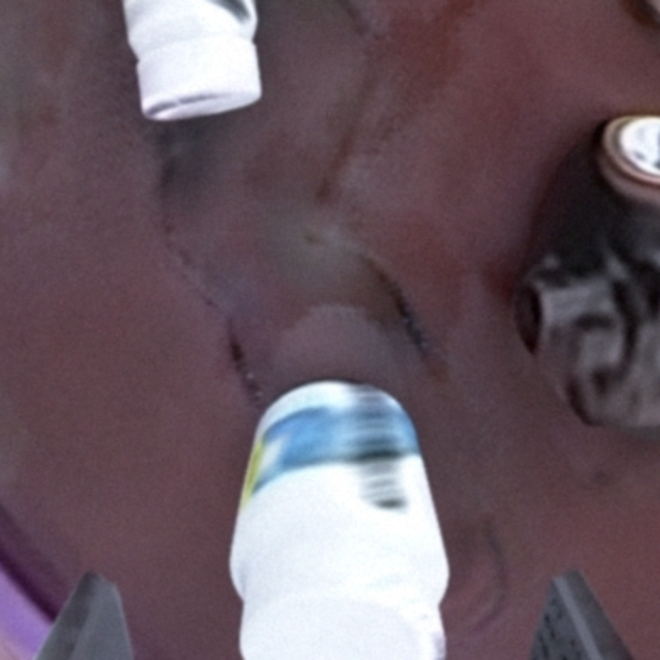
The distance separating the large white pill bottle at (369,466) and the small white pill bottle at (165,0) is roughly 0.106 m.
The z-distance from the camera to the small white pill bottle at (165,0) is 0.110 m.
The range from the camera to the large white pill bottle at (369,466) is 0.131 m.
